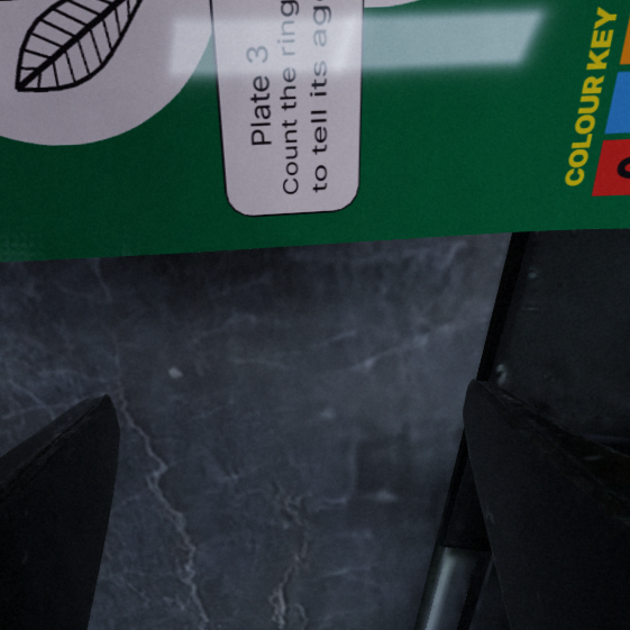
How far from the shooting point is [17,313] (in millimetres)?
172

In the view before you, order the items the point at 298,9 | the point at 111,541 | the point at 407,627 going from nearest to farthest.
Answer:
the point at 298,9, the point at 111,541, the point at 407,627

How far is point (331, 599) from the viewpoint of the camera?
218 millimetres

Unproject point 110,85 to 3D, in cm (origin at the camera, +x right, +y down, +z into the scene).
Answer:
(-2.9, -3.3, 10.2)

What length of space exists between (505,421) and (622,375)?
0.083 metres

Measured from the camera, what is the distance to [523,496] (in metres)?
0.111

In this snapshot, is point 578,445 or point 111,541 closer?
point 578,445

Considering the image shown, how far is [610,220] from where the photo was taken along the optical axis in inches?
4.75

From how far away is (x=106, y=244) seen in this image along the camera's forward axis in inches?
4.48

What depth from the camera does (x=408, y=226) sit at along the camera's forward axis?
11.8cm

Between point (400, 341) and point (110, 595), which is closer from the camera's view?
point (400, 341)

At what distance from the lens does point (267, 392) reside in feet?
0.606

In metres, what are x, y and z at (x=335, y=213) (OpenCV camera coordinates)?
(0.003, -0.016, 0.115)

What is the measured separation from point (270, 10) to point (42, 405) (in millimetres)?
125

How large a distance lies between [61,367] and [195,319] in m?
0.037

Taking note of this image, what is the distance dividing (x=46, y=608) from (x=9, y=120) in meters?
0.072

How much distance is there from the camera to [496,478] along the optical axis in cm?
12.7

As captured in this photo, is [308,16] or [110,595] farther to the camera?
[110,595]

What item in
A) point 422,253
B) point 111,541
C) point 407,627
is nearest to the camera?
point 422,253

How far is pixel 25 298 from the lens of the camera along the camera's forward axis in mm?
170

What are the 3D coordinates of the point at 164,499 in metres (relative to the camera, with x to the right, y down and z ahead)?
(-0.042, 0.051, 0.199)

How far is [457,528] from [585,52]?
0.463 feet

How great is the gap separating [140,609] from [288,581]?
46mm
